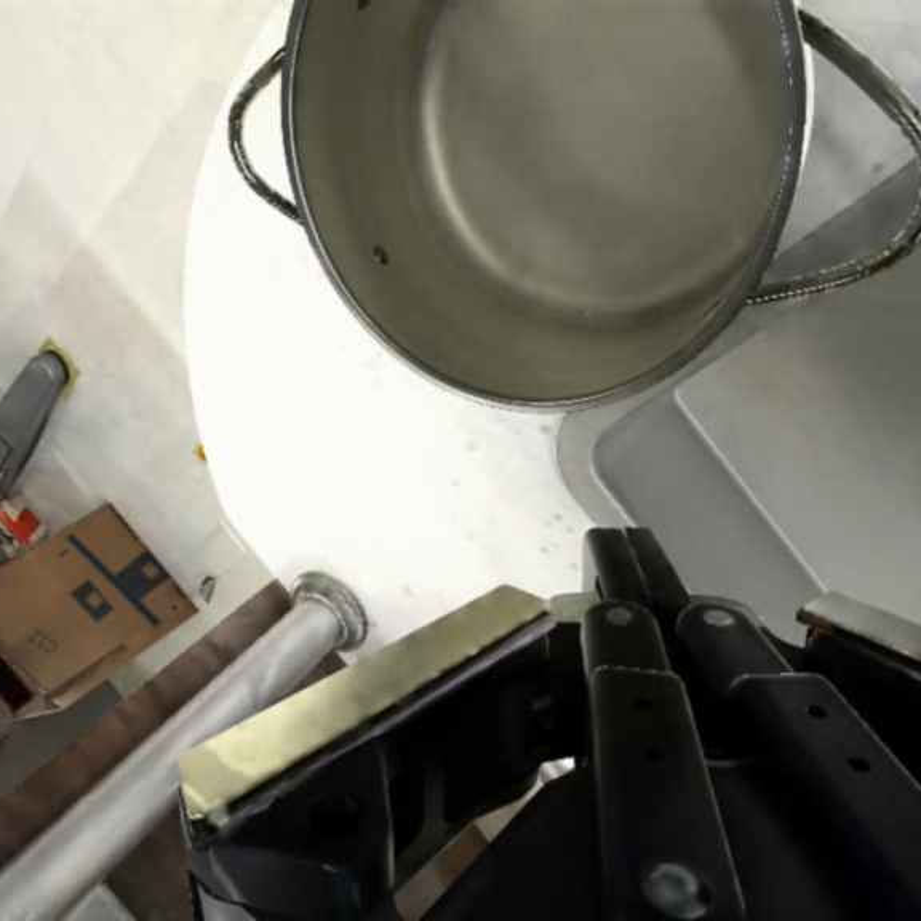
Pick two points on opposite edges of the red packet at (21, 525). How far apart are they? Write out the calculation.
Physical size ≈ 11.3 cm
Edges: (0, 498), (34, 541)
Size in pixels = √((34 - 0)² + (541 - 498)²) = 55 px
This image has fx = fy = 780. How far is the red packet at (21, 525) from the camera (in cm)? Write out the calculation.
Depth = focal length × physical size / size in pixels = 780 × 11.3 / 55 = 160.3 cm
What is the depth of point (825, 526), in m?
0.313
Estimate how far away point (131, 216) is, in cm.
114.9
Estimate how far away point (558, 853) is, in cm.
8.1
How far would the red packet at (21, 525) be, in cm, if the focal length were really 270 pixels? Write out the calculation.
Depth = focal length × physical size / size in pixels = 270 × 11.3 / 55 = 55.5 cm
